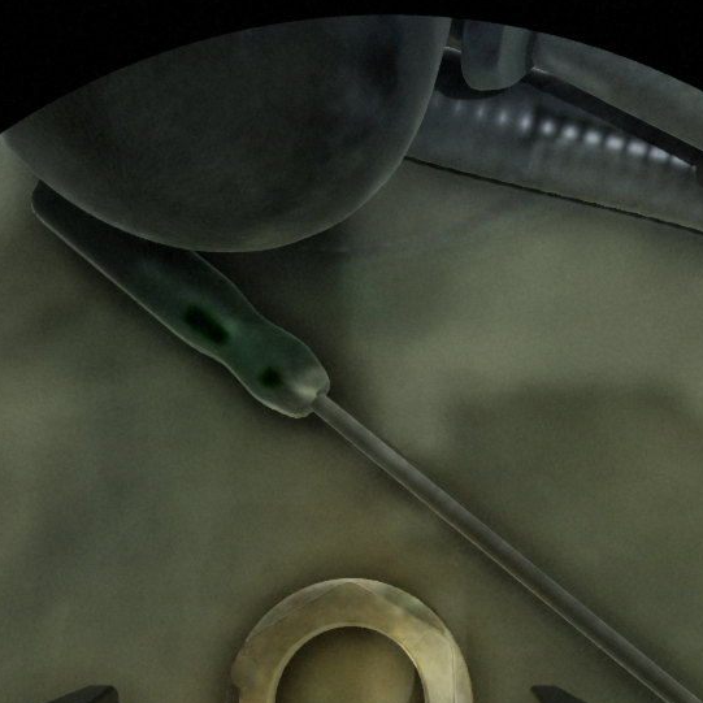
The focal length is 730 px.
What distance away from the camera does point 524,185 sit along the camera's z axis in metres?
0.176

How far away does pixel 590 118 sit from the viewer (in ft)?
0.531

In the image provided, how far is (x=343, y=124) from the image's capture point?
4.62 inches

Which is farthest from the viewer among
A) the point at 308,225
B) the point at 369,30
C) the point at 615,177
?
the point at 615,177

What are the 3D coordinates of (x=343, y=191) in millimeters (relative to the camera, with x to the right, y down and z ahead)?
(-1, -28, 131)

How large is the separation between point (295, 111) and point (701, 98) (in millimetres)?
77

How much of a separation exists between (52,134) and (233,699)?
0.101m

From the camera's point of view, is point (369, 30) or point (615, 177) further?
point (615, 177)

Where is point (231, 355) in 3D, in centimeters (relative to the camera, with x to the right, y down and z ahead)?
(-2.5, 0.1, 15.2)

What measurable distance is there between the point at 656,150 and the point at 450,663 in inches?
4.56

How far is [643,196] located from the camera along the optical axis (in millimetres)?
165

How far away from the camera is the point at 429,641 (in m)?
0.128

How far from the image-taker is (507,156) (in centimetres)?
16.9

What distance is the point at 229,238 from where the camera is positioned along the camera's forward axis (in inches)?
5.33

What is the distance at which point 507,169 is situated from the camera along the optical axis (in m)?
0.171

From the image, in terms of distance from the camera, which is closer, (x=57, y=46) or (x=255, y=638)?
(x=57, y=46)

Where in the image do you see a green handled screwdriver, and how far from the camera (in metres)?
(218, 326), 0.153 metres
